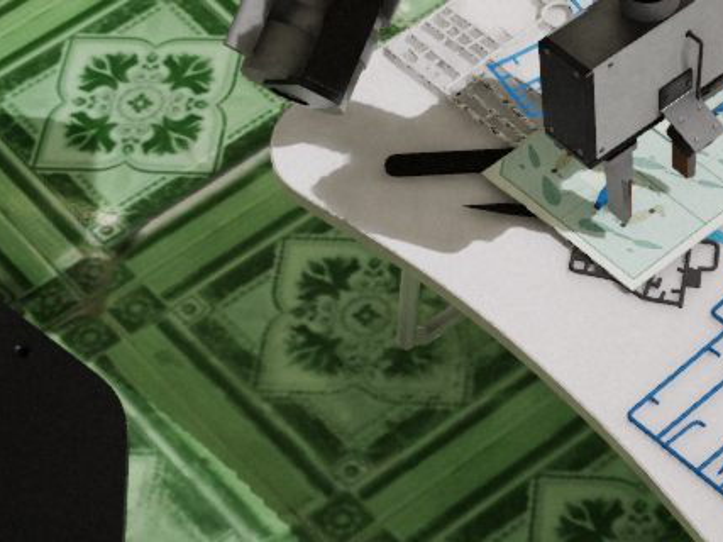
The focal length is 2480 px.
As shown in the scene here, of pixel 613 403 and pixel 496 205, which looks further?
pixel 496 205

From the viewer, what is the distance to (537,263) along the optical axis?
64.96 inches

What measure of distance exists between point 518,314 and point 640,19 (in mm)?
231

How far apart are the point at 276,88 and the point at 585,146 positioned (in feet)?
0.87

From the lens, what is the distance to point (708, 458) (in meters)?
1.53

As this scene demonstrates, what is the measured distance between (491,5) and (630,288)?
29.0 centimetres

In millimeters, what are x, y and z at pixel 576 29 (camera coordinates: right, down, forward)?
(130, -146, 1497)

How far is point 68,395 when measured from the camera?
158.1 centimetres

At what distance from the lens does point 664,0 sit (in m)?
1.48

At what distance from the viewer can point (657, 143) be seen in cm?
169.8

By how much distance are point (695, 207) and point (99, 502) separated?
1.465 ft

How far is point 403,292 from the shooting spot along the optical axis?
1.89 metres

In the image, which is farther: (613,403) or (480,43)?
(480,43)

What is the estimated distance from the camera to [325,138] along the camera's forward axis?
1742mm

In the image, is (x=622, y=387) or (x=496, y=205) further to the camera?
(x=496, y=205)

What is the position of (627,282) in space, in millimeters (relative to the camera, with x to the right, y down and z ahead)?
(174, 7, 1624)

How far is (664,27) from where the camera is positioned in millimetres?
1494
